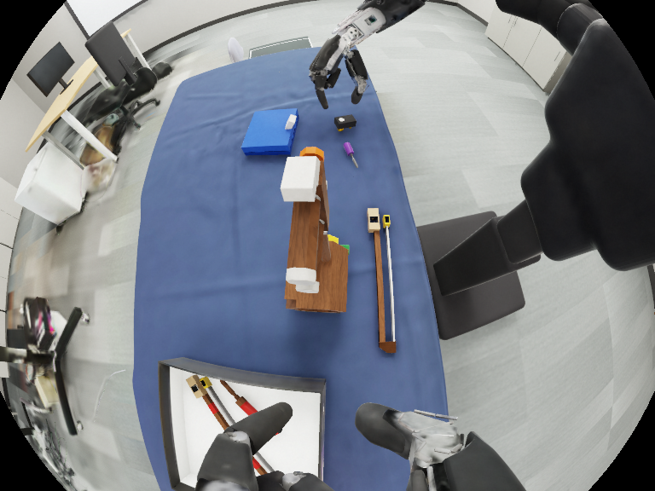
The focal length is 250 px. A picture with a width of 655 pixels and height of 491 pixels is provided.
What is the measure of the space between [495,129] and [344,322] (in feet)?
6.000

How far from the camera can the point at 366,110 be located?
50.5cm

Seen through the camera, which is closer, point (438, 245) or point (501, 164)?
point (438, 245)

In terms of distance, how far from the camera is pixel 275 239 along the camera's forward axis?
1.365 feet

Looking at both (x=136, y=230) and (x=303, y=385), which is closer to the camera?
(x=303, y=385)

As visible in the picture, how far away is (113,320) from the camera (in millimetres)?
1086

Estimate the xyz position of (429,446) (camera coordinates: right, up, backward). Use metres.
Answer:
(0.039, -0.076, -0.066)

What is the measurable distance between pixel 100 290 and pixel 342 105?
5.960 feet

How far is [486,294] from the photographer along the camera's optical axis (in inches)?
36.16

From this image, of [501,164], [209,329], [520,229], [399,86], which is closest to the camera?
[209,329]

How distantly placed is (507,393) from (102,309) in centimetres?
243.2

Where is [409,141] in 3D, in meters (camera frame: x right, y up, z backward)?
(0.495, 0.628, -1.337)

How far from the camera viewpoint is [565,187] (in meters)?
0.244

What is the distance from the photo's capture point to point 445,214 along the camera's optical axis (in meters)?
1.175

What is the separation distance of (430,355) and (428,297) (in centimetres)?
9.5

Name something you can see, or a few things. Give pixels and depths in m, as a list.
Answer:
- bow (371,213): 0.403 m

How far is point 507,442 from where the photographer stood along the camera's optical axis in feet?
2.472

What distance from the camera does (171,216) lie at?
44.8cm
